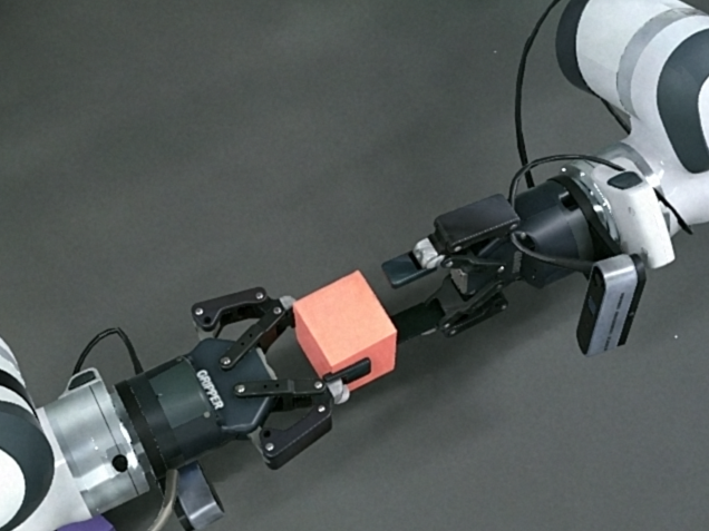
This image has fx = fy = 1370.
- Is the separation between point (542,428) and the camera under 2 m?
A) Yes B) No
- A)
- I wonder if point (440,35) is further away from the camera than the coral block @ (359,321).
A) Yes B) No
- A)
- Of point (159,65) and point (671,192), which is a longer way from the camera?
A) point (159,65) B) point (671,192)
- A)
- Please identify which of point (83,272) and point (1,391) is nearest the camera.
A) point (1,391) B) point (83,272)
- A)
